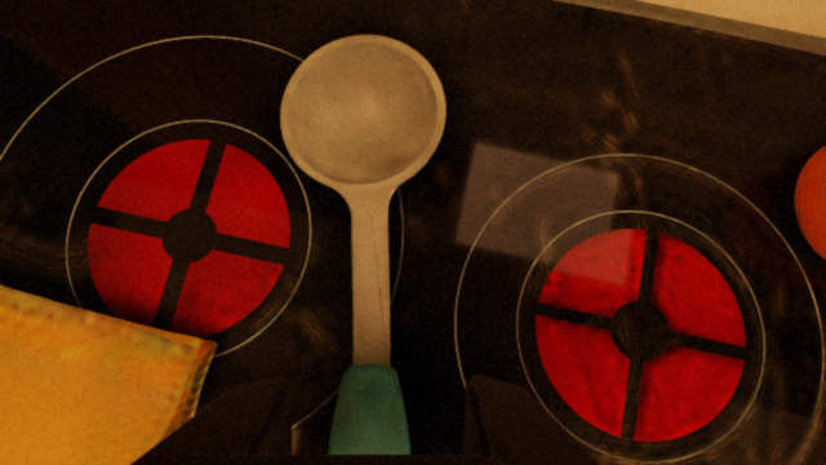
Relative to the gripper, pixel column 154, row 416 is on the left.
For the arm to point straight at the grey ladle spoon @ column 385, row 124, its up/down shift in the gripper's own frame is 6 cm up.
In the wrist view, the vertical jog that puts the tool tip in line with pixel column 776, row 247 is 3 cm up.
